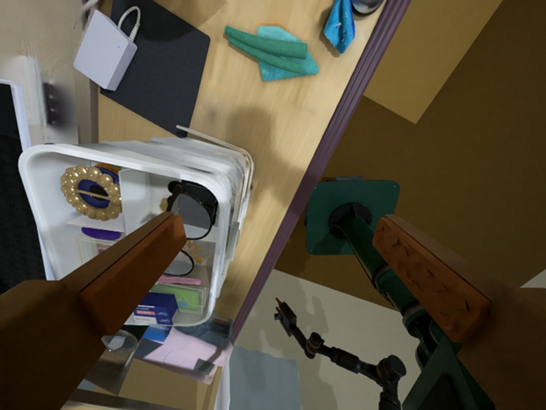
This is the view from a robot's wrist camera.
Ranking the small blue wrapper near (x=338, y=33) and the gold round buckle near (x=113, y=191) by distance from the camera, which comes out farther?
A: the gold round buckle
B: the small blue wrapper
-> B
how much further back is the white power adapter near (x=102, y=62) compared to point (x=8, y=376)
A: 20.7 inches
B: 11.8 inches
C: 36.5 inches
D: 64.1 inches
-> B
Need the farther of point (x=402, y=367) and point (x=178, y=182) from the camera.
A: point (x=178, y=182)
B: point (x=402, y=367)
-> B
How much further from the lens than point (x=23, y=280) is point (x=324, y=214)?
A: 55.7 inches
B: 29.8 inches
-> B
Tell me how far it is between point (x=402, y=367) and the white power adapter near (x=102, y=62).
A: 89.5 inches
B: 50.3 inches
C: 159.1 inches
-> B
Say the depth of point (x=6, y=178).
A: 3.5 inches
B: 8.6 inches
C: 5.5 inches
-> B
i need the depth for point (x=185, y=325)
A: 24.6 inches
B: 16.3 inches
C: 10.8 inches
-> C
